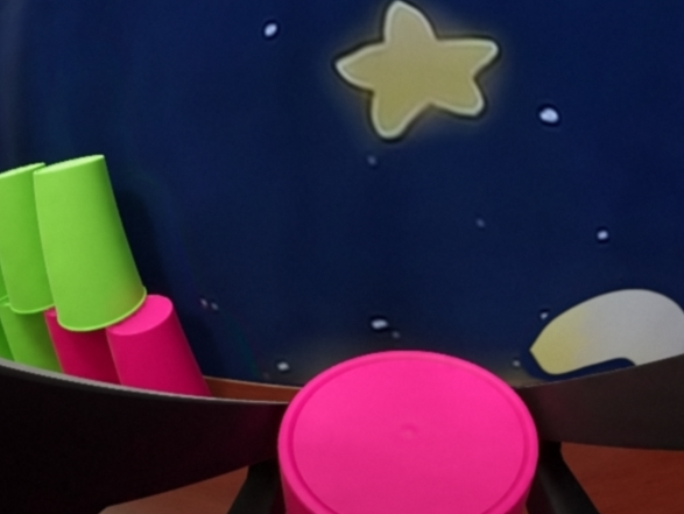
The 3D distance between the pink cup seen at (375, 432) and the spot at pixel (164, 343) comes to 16.3cm.
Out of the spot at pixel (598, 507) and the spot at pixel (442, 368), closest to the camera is the spot at pixel (442, 368).
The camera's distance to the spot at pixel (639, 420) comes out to 3.0cm.
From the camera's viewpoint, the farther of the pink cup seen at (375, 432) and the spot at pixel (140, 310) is the spot at pixel (140, 310).
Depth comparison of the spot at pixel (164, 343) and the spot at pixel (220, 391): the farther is the spot at pixel (220, 391).
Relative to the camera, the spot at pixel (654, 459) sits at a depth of 15.3cm.
